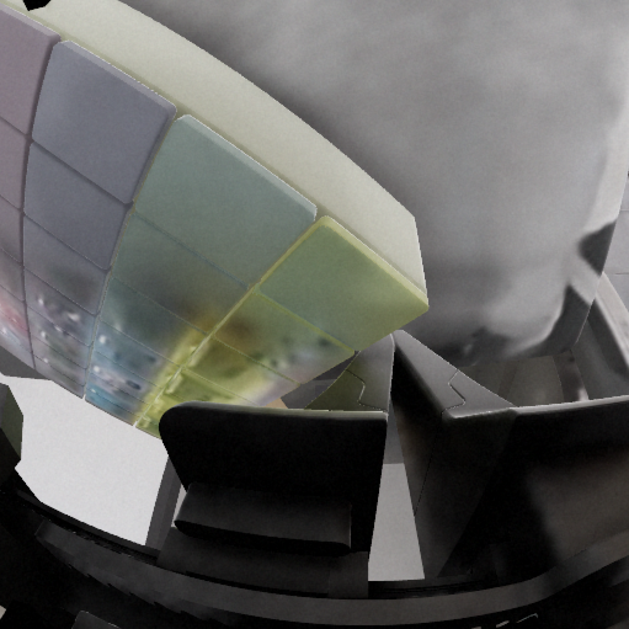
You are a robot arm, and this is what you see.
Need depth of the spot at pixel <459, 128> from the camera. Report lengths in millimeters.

80 mm

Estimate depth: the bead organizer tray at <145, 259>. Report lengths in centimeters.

7.1 cm

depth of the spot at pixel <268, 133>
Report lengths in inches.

2.5 in

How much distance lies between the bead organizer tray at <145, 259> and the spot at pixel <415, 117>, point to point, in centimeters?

7.9 cm

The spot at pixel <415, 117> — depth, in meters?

0.080 m

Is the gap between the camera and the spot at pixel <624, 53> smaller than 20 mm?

No

